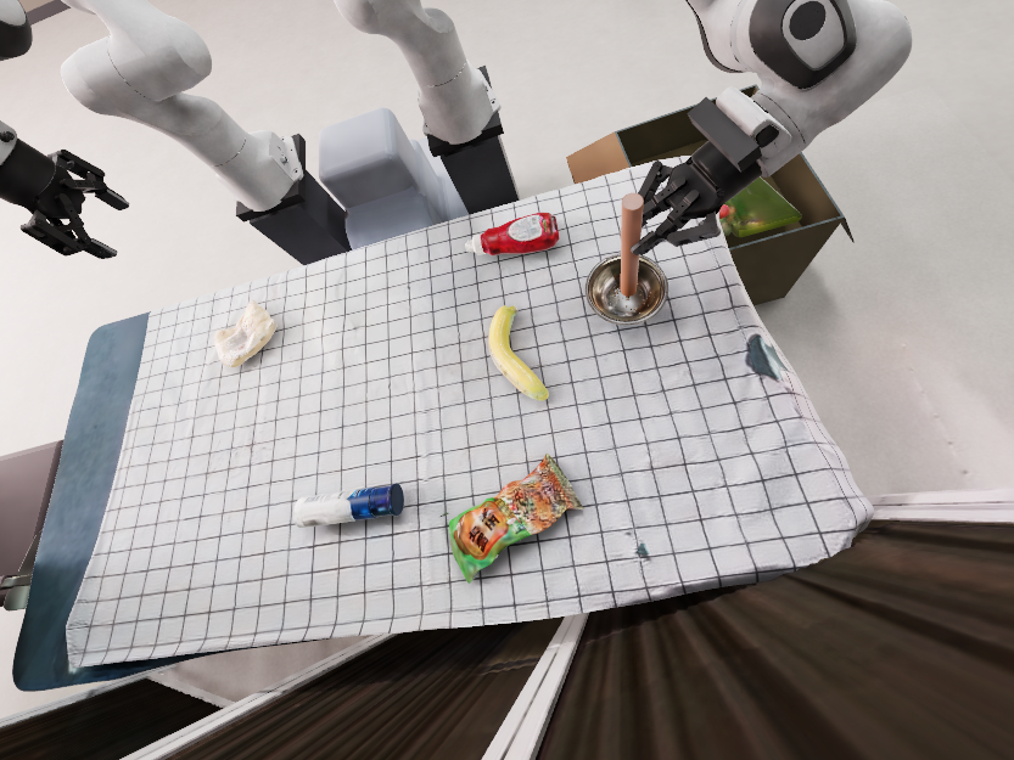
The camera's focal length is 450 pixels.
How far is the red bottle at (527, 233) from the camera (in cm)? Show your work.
True size ~ 14.6 cm
Opposite edges: (480, 241), (557, 228)
Size in the image = sqrt((557 - 480)**2 + (241 - 228)**2) = 78 px
Depth = focal length * true size / size in the image = 450 * 14.6 / 78 = 84.2 cm
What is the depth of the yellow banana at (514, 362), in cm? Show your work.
True size ~ 16.1 cm
Opposite edges: (496, 312), (527, 396)
Size in the image = sqrt((527 - 496)**2 + (396 - 312)**2) = 90 px
Depth = focal length * true size / size in the image = 450 * 16.1 / 90 = 80.5 cm
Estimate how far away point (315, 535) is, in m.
0.759
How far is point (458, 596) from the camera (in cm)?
66.9
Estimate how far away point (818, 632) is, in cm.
37.2
